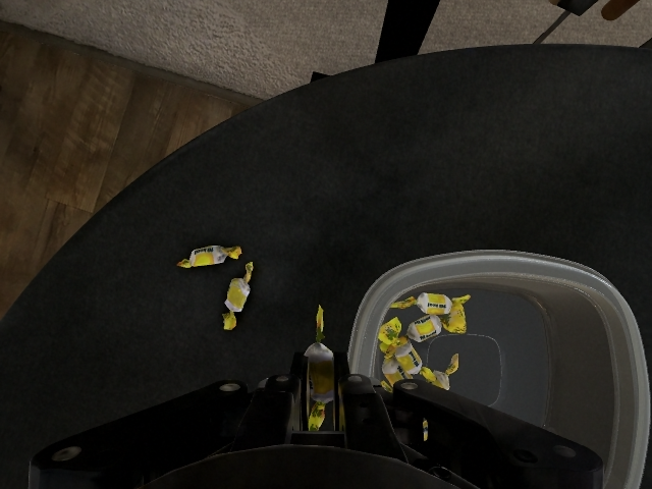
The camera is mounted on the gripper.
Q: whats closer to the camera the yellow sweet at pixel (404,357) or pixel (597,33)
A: the yellow sweet at pixel (404,357)
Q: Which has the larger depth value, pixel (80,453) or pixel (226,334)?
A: pixel (226,334)
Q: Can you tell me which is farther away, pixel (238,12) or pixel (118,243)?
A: pixel (238,12)
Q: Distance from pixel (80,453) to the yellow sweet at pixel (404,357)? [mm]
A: 204 millimeters
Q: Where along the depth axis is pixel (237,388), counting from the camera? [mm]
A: 118 millimeters
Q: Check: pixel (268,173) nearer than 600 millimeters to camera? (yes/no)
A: yes
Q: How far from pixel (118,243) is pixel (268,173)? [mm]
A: 127 millimeters
